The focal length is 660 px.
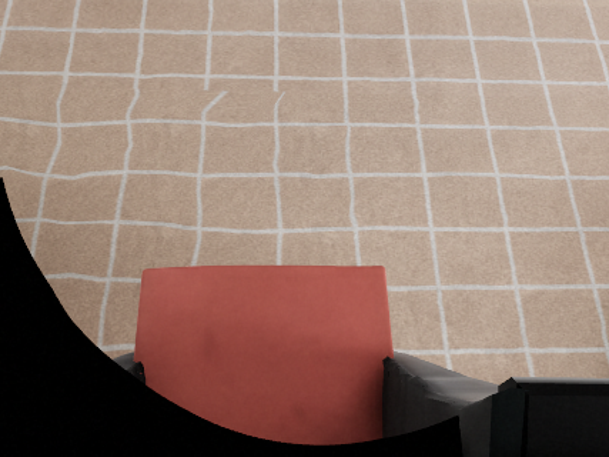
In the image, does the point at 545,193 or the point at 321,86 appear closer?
the point at 545,193

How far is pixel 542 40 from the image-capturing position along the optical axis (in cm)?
48.8

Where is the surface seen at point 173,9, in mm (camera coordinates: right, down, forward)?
(-95, -159, 481)

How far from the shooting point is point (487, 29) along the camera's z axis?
1.609 feet

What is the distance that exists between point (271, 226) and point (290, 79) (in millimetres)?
115

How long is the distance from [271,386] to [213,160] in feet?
1.15

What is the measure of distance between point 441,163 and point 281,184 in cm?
10.6

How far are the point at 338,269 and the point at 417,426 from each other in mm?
31

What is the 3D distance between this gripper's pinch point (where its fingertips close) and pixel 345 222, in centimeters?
30.8

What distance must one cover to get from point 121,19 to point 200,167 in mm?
138

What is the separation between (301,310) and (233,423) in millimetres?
17

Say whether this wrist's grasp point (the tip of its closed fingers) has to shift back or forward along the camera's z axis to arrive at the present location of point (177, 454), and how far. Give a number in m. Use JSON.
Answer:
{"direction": "back", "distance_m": 0.088}

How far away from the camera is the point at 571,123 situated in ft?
1.49

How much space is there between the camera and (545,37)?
490 mm

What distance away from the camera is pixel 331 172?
1.401 ft

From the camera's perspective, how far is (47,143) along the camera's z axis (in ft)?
1.39

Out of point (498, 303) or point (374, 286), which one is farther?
point (498, 303)

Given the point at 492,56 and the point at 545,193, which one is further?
the point at 492,56

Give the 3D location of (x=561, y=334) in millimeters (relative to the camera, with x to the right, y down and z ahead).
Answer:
(150, 62, 387)

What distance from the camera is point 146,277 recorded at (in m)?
0.09

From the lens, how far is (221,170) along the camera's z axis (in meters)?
0.42

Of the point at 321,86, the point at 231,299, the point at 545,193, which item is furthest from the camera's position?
the point at 321,86

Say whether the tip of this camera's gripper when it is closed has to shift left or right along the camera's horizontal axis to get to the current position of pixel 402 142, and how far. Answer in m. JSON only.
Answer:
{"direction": "right", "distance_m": 0.071}

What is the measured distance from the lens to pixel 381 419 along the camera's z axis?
8.5 centimetres

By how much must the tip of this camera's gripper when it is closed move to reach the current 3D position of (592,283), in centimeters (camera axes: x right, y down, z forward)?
(18.1, 0.6, 29.6)

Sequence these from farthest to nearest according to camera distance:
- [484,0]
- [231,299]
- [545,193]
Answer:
[484,0] > [545,193] > [231,299]

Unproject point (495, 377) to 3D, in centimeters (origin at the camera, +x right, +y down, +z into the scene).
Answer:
(10.8, 8.4, 37.3)
